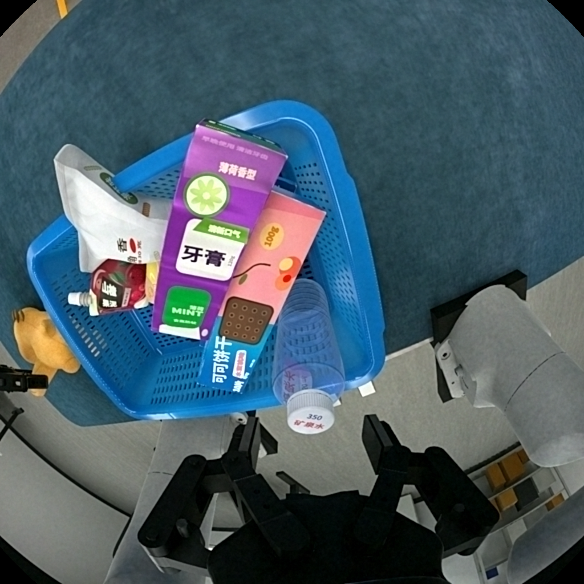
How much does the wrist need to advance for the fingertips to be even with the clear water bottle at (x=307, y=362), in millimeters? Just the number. 31
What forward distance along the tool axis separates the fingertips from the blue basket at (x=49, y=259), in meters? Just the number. 0.074
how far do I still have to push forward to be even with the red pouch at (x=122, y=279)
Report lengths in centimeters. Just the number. 8.4
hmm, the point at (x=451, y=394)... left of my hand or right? right
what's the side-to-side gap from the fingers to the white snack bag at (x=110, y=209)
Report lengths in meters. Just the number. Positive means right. -0.149
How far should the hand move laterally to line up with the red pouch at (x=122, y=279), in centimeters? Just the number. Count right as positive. -18.2
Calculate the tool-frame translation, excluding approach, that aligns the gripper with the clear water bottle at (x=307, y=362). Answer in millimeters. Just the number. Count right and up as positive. [-2, 35]
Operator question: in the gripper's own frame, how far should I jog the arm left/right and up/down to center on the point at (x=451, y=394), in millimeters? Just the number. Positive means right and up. [269, -119]
